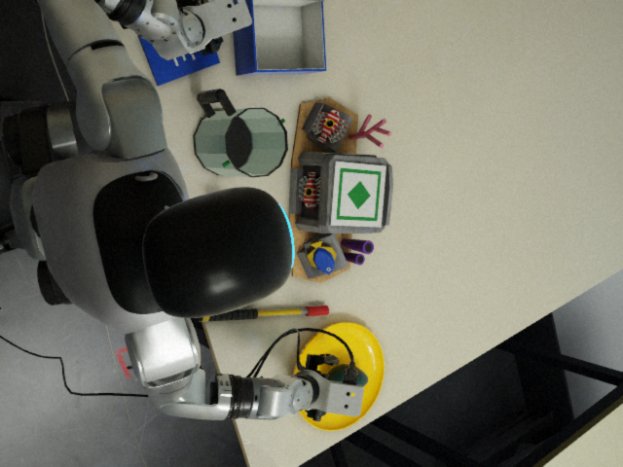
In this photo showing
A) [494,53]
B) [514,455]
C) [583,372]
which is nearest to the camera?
[494,53]

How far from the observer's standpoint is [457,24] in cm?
142.5

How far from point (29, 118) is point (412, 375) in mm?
853

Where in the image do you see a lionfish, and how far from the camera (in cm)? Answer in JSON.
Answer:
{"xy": [330, 117], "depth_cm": 124.7}

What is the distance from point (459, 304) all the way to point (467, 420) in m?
1.332

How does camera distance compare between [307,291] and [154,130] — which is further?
[307,291]

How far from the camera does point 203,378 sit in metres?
1.032

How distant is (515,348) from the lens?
2.244 metres

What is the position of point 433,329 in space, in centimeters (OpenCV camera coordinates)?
(24.7, 19.4, 147.4)

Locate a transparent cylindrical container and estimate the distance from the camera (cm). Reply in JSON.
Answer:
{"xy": [241, 144], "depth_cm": 119.6}

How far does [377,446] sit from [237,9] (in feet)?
4.369

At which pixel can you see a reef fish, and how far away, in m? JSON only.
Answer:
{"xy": [326, 256], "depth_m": 1.260}

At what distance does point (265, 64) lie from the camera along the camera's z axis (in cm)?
120.4

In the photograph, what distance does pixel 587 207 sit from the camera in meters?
1.694

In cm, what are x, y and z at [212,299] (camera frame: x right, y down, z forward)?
(-8.6, 5.7, 63.6)

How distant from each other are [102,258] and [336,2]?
2.335 feet

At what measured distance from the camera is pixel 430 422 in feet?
8.501

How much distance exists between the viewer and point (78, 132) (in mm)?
1147

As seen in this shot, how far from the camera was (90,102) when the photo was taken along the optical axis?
769 millimetres

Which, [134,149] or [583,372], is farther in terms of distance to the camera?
[583,372]

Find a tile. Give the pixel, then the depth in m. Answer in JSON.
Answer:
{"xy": [368, 192], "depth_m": 1.216}
